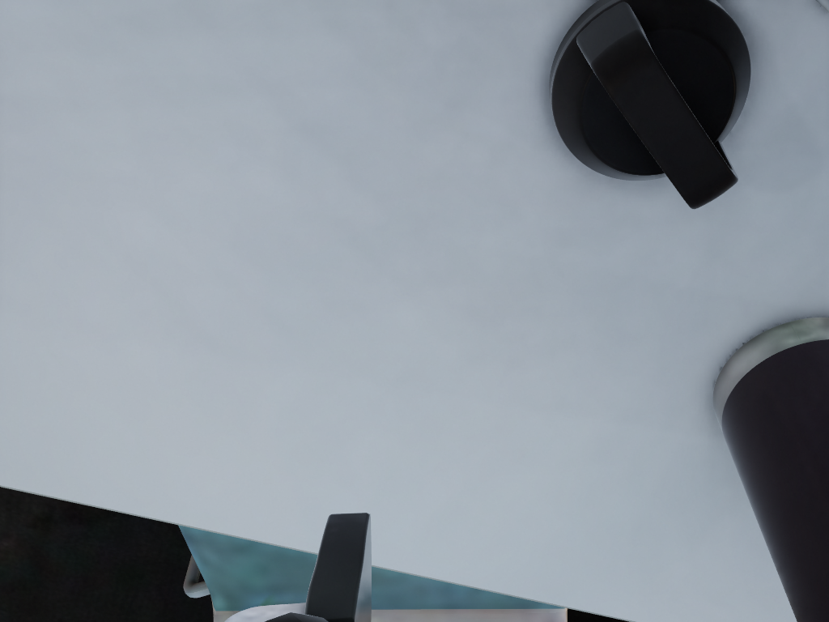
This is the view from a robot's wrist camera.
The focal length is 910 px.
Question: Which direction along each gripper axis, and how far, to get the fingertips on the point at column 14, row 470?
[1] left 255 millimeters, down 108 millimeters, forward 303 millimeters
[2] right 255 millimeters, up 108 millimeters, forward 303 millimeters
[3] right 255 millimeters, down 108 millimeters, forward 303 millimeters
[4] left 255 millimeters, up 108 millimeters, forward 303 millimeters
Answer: [1] left 255 millimeters, down 108 millimeters, forward 303 millimeters

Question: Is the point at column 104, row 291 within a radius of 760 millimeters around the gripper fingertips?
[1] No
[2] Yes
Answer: [2] Yes

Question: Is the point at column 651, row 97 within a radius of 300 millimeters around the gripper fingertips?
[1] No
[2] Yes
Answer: [2] Yes

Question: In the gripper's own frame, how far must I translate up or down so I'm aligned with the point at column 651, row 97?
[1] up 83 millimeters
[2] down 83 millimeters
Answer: [1] up 83 millimeters

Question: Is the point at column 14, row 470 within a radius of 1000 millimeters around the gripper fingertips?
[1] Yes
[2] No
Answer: [1] Yes

